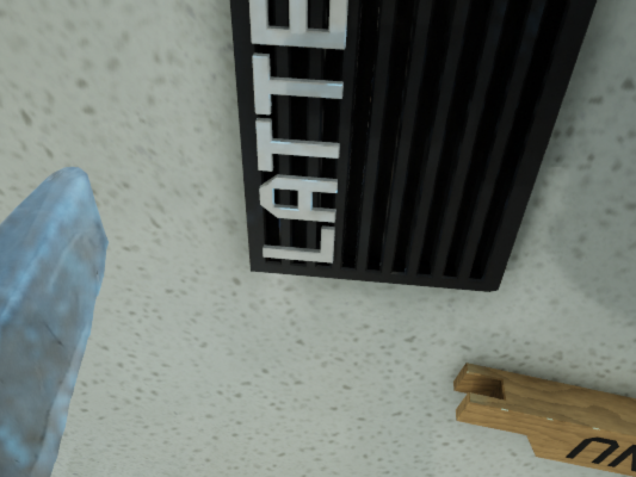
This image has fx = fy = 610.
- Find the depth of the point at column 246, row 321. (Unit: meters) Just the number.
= 0.234
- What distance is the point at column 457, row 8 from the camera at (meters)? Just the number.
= 0.134
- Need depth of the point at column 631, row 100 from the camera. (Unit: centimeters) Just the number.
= 15.7
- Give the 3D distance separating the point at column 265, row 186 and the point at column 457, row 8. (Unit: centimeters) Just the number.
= 6.9
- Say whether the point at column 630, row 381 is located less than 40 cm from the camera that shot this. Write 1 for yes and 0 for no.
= 1
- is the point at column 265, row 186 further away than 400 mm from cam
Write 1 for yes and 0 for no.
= 0
